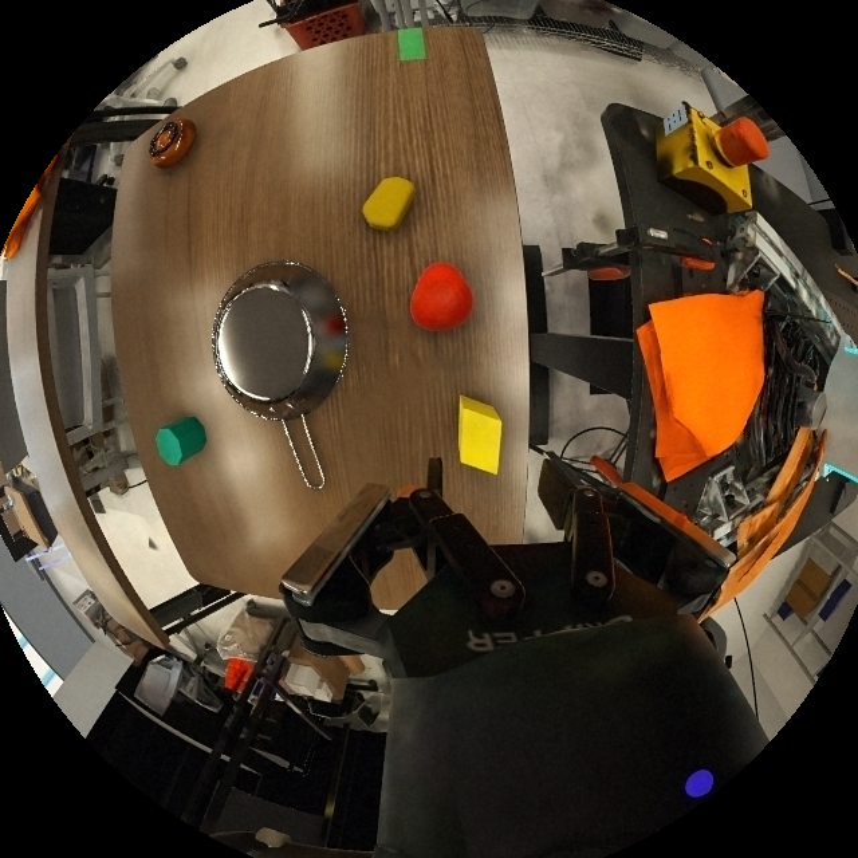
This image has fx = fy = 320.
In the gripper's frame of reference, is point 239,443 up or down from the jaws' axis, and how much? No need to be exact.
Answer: down by 0.02 metres
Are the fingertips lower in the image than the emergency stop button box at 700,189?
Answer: yes
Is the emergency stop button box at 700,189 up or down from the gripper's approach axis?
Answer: up
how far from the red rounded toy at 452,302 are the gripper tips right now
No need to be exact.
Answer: about 0.10 metres
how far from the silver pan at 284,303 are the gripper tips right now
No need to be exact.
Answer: about 0.18 metres
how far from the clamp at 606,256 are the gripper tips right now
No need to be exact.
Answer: about 0.24 metres
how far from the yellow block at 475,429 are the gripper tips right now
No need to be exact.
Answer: about 0.05 metres
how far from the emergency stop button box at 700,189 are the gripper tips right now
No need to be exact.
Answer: about 0.30 metres
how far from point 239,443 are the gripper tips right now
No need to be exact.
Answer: about 0.24 metres
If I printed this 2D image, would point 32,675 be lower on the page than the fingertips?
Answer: yes
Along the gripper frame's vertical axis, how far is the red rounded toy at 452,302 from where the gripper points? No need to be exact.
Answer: up by 0.09 metres
